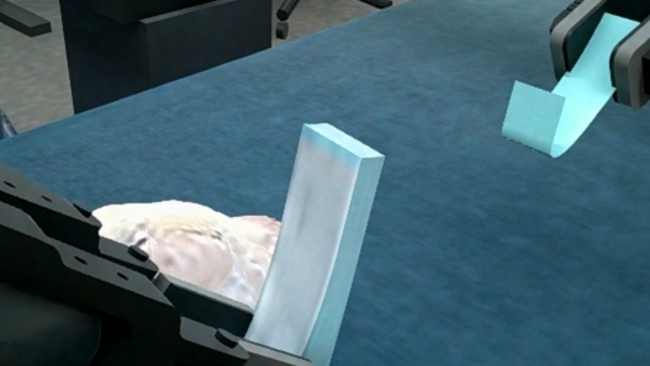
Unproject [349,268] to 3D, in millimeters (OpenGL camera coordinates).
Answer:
(6, -20, -198)

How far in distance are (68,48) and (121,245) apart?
2.184ft

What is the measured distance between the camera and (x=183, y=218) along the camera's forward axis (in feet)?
0.966

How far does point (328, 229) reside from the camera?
19.4 cm

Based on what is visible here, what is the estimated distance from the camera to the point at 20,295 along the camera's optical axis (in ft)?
0.417

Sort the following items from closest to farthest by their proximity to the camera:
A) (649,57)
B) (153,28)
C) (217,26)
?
(649,57)
(153,28)
(217,26)

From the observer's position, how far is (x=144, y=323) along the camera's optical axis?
146 millimetres

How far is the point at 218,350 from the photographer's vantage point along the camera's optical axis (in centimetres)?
15.9

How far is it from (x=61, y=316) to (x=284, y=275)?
8.3 centimetres

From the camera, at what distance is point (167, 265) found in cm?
27.6

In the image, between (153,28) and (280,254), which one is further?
(153,28)

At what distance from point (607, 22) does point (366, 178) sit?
4.56 inches

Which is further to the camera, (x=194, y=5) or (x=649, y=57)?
(x=194, y=5)

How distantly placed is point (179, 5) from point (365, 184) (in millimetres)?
576

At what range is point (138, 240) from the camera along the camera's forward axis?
0.917ft

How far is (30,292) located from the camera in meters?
0.131

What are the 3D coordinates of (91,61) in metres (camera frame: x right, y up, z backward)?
(-0.217, 0.114, -0.786)

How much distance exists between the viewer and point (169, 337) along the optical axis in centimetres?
15.1

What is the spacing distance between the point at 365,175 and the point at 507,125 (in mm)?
78

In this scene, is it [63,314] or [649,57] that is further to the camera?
[649,57]

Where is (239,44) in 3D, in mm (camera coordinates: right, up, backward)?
(-79, 129, -782)

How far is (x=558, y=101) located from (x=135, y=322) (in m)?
0.141

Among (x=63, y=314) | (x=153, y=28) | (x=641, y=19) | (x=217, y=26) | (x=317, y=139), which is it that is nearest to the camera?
(x=63, y=314)
